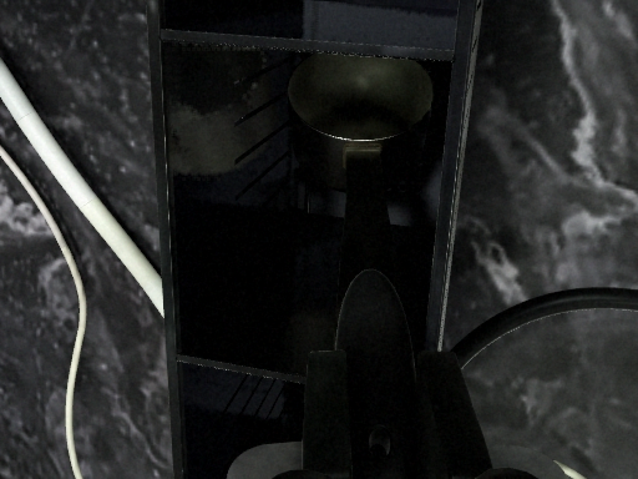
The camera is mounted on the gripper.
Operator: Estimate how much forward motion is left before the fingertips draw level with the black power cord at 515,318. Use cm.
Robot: 8 centimetres.
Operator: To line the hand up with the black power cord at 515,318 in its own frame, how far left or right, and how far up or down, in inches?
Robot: Right by 2 inches; down by 1 inch.
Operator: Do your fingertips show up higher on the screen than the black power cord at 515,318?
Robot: No.
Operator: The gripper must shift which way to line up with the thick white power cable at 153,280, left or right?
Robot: Left.
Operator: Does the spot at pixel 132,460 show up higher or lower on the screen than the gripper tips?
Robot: In the picture, the spot at pixel 132,460 appears lower than the gripper tips.
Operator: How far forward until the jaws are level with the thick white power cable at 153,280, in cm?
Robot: 14 centimetres.
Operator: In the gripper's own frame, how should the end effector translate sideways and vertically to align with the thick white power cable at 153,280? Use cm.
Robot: Left by 8 centimetres; down by 4 centimetres.
